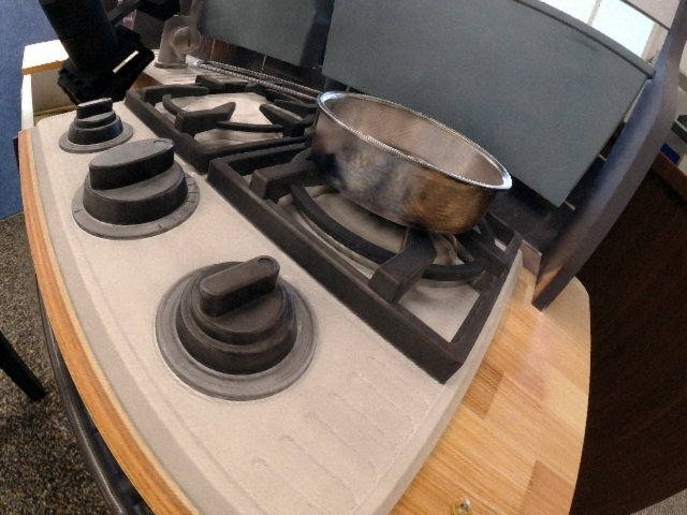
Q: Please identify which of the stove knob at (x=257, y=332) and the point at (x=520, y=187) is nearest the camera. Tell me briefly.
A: I'd say the stove knob at (x=257, y=332).
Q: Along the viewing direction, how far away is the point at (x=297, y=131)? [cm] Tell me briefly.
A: Around 18.5 cm.
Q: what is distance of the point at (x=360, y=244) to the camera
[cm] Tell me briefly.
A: The depth is 11.6 cm.
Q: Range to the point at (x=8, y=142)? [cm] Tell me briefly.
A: Maybe 49.8 cm.
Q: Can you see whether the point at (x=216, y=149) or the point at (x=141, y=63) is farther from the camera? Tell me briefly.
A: The point at (x=141, y=63), it's more distant.
